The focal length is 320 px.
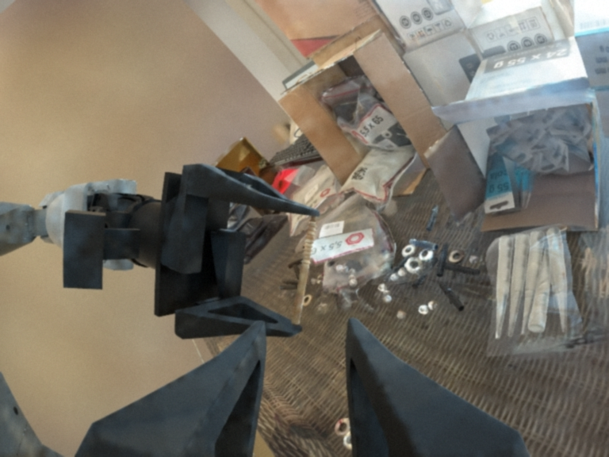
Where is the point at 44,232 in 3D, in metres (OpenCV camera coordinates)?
(-0.530, 0.009, 0.491)

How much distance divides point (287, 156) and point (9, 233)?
929 mm

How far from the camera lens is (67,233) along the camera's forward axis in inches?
5.39

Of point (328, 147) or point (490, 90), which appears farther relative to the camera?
point (328, 147)

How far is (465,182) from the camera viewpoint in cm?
39.6

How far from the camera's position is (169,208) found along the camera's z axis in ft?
0.653

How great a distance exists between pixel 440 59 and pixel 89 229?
58.6 cm

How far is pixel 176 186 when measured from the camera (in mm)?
204

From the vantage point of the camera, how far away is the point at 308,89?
0.595 meters

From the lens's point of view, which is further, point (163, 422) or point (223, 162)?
point (223, 162)

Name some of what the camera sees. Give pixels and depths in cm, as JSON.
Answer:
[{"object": "brass bolt", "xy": [304, 270], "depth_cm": 18.2}]

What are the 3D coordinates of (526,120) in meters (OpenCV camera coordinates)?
(0.285, -0.139, 0.318)

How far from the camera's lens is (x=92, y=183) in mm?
293

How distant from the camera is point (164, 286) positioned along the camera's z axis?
0.673 ft

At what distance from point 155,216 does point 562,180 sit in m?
0.483

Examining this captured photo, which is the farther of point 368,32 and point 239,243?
point 368,32

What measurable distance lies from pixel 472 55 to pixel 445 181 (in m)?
0.260

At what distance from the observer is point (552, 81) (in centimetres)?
26.6
